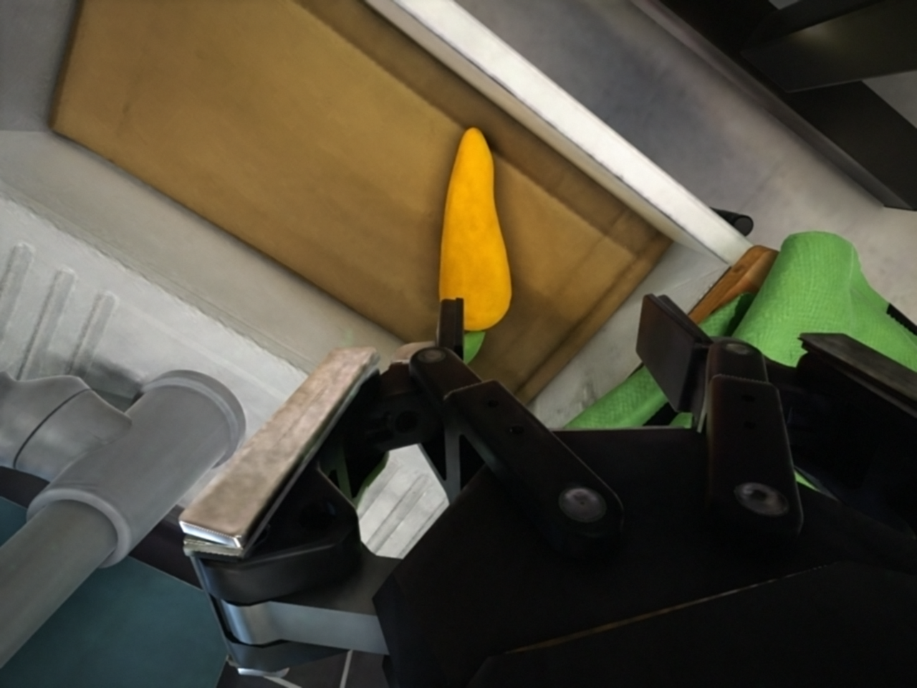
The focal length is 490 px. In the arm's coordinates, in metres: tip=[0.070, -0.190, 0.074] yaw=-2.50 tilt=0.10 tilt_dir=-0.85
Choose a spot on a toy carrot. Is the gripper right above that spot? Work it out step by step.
Toy carrot: pixel (466, 200)
Spot straight below the gripper: (514, 247)
Offset right in the picture: about -0.026 m
Offset up in the picture: about 0.030 m
Picture right, in the arm's axes = (cos(yaw), sin(yaw)) = (cos(-2.50), sin(-2.50)) = (-0.801, -0.598)
Picture up, in the arm's axes = (-sin(yaw), cos(yaw)) = (0.598, -0.801)
Move = offset right * picture right + offset up * picture up = -0.026 * (-0.801, -0.598) + 0.030 * (0.598, -0.801) = (0.039, -0.008) m
New position = tip + move = (0.070, -0.190) + (0.039, -0.008) = (0.109, -0.198) m
Length of the move = sqrt(0.039^2 + (-0.008)^2) = 0.040 m
Lined up (within 0.02 m)? 0.040 >= 0.02, so no
